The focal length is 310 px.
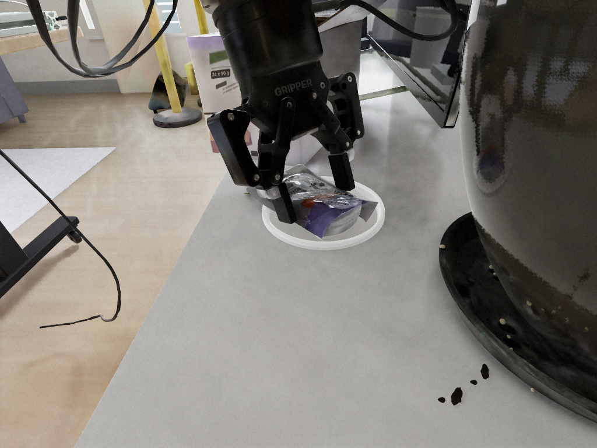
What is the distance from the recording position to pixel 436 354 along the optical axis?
7.17 inches

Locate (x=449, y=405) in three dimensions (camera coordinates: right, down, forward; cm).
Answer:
(7.8, 9.3, 16.0)

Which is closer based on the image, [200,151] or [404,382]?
[404,382]

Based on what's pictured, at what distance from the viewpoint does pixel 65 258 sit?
3.778ft

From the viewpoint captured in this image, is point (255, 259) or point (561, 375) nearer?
point (561, 375)

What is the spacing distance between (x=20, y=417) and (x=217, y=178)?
114.5 cm

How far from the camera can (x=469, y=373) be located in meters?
0.17

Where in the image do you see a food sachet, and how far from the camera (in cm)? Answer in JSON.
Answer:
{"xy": [327, 205], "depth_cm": 27.0}

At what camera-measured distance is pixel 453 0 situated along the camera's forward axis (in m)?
0.19

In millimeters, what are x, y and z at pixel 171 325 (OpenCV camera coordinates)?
(-84, 67, 205)

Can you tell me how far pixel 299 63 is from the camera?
0.23 metres

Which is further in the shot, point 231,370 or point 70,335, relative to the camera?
point 70,335

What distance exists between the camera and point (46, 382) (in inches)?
30.56

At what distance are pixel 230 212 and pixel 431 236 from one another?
18.8 centimetres

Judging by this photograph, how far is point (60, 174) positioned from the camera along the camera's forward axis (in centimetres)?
169.7

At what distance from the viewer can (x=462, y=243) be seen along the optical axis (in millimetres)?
250

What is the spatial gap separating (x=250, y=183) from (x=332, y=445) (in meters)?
0.17

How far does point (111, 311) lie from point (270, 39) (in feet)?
3.28
